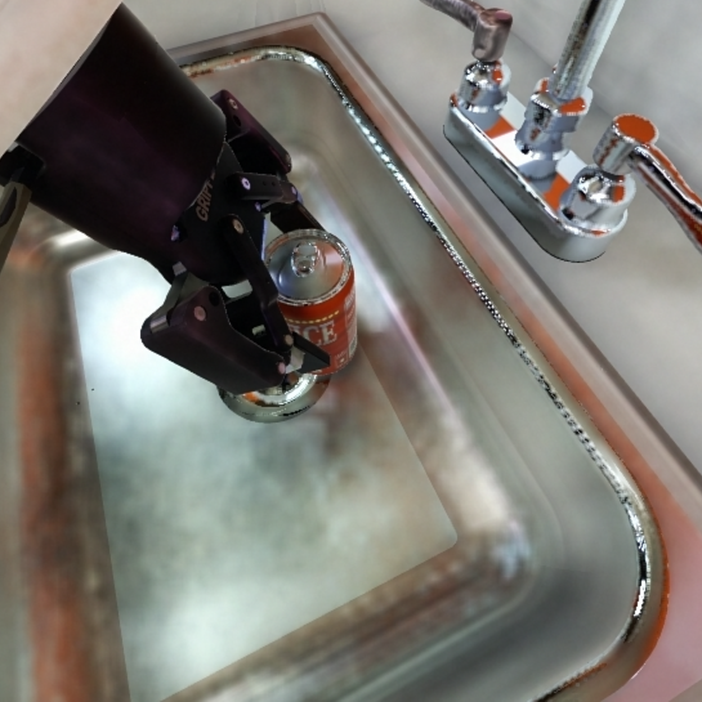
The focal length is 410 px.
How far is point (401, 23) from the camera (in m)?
0.341
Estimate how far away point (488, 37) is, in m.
0.218
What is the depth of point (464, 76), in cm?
24.4
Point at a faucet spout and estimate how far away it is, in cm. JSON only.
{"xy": [606, 10], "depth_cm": 16.9}
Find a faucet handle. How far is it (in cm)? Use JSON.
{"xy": [626, 143], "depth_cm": 16.9}
